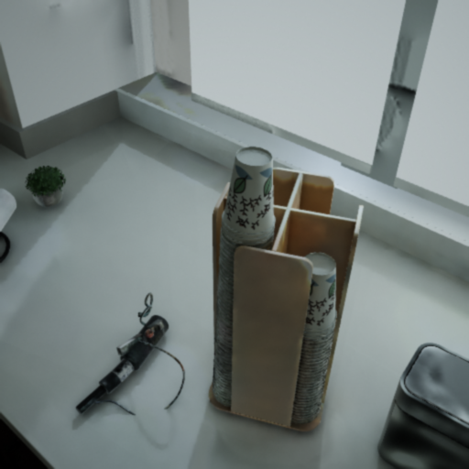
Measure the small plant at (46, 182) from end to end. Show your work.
Real span ≈ 12.1 cm
Endpoints: (35, 167), (59, 201)
Apparent span = √((59 − 35)² + (201 − 167)²) = 42 px
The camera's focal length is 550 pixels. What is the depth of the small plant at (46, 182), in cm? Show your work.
Distance from the camera = focal length × real span ÷ apparent span = 550 × 12.1 ÷ 42 = 158.5 cm
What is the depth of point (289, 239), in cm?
96.0
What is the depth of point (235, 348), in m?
1.000
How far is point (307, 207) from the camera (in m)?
1.051
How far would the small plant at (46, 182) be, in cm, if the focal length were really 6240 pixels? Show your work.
Distance from the camera = focal length × real span ÷ apparent span = 6240 × 12.1 ÷ 42 = 1797.7 cm
